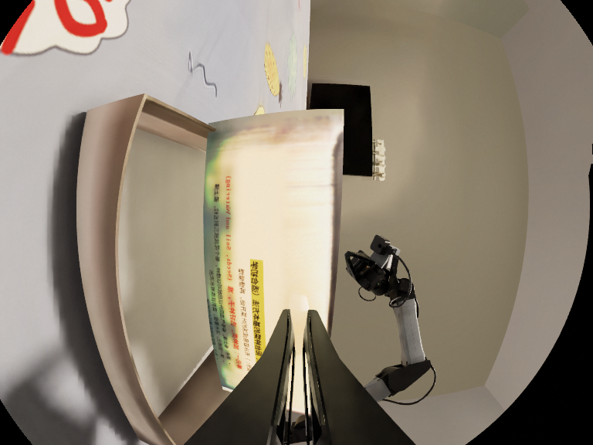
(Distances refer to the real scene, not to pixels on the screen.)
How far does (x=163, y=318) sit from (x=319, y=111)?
150 mm

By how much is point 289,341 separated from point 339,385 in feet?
0.087

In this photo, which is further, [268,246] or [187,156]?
[187,156]

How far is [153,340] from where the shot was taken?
0.116m

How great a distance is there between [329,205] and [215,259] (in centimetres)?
6.7

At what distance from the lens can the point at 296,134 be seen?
0.102 meters

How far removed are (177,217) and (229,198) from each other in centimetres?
5.4

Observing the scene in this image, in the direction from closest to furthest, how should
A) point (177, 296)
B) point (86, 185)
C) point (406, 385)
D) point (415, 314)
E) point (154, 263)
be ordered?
point (86, 185) → point (154, 263) → point (177, 296) → point (406, 385) → point (415, 314)

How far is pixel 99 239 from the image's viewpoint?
0.062m

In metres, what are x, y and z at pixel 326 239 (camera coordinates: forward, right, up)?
(0.104, 0.013, -0.007)

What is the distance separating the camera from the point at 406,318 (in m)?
0.559

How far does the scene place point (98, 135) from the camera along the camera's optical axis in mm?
62

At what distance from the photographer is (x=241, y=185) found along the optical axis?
11.3 centimetres

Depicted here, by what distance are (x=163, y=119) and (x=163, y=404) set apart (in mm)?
178

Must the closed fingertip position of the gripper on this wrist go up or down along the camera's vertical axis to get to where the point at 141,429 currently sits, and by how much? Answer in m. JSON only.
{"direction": "down", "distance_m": 0.071}

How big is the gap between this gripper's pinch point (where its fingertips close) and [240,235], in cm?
4.9

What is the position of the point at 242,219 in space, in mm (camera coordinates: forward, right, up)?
(114, -27, 2)

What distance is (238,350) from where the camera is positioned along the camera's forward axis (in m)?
0.126

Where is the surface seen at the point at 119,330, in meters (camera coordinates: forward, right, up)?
(0.060, -0.061, -0.037)

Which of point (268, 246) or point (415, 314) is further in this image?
point (415, 314)

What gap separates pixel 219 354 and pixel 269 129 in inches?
5.40

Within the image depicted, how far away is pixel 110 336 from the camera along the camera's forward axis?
0.212 ft

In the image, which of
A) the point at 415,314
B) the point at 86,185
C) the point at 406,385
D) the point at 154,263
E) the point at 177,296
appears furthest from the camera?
the point at 415,314

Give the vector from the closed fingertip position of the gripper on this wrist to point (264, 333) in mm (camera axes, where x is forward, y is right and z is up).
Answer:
(14, -18, -14)

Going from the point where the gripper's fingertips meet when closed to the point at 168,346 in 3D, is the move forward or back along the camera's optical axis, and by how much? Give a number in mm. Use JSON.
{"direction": "forward", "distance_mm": 30}

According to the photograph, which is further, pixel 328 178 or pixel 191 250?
pixel 191 250

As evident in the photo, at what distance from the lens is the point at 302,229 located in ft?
0.347
